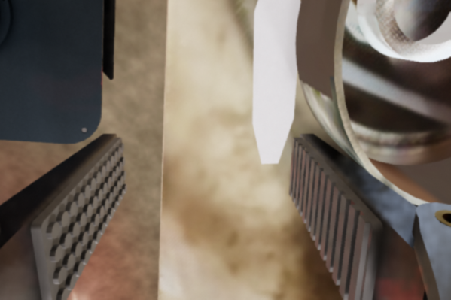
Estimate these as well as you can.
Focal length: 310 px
Query: Could you say whether the surface at (392, 119) or the white strip is closer to the end effector tips?
(a) the white strip
(b) the surface at (392, 119)
Result: (a)
Query: What's the lateral misalignment of the surface at (356, 46) relative to the jaws?
(a) left 2.4 inches
(b) right 2.4 inches
Result: (b)
Query: Along the approach direction, how far is the surface at (356, 46) past the fingertips?
(a) 0.1 inches
(b) 0.9 inches
(c) 0.5 inches
(d) 0.2 inches
Result: (b)
